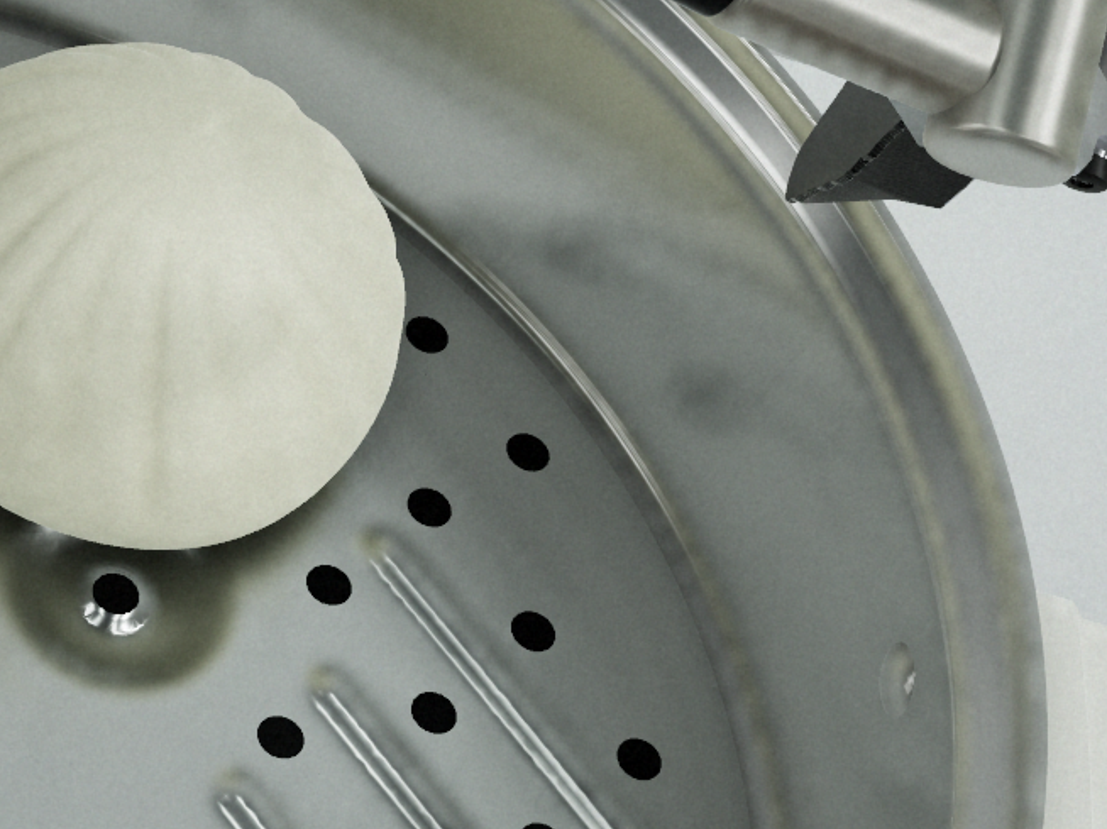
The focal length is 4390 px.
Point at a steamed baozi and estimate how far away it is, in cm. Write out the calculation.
Position in the image: (192, 251)
Endpoints: (136, 42), (136, 547)
Size in pixels = 547 - 42 = 505 px
Real size: about 7.2 cm
Depth = focal length * real size / size in pixels = 4390 * 7.2 / 505 = 62.6 cm
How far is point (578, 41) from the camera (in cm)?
64.5
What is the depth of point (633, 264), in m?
0.657
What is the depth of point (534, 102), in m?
0.657
